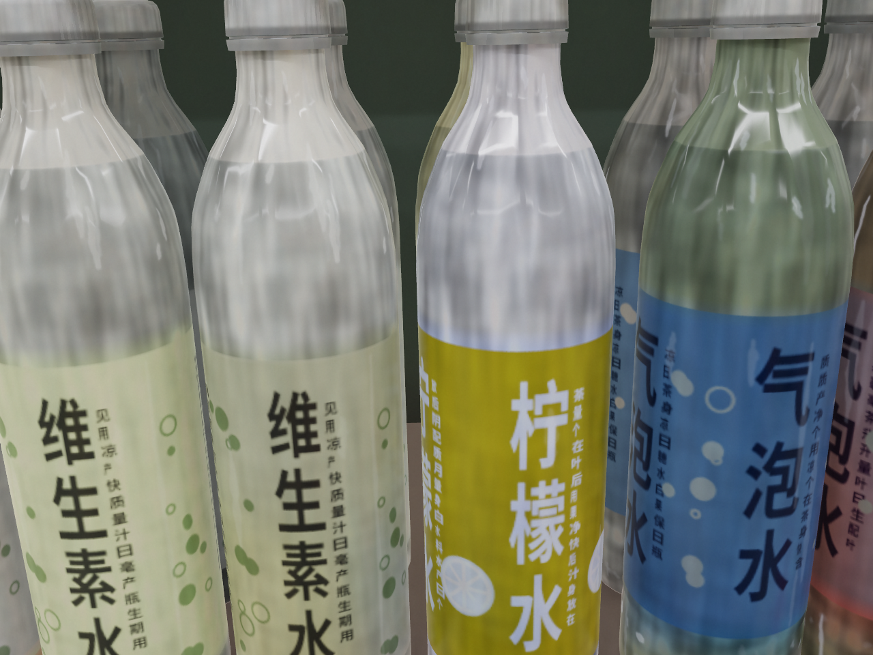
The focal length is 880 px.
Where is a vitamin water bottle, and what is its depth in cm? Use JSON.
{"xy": [323, 417], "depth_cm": 25.5}
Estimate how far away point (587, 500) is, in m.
0.276
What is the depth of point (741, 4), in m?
0.238
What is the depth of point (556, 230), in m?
0.243
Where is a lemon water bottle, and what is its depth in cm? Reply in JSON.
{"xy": [515, 577], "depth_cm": 27.5}
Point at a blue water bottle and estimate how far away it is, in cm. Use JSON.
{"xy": [738, 173], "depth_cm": 24.0}
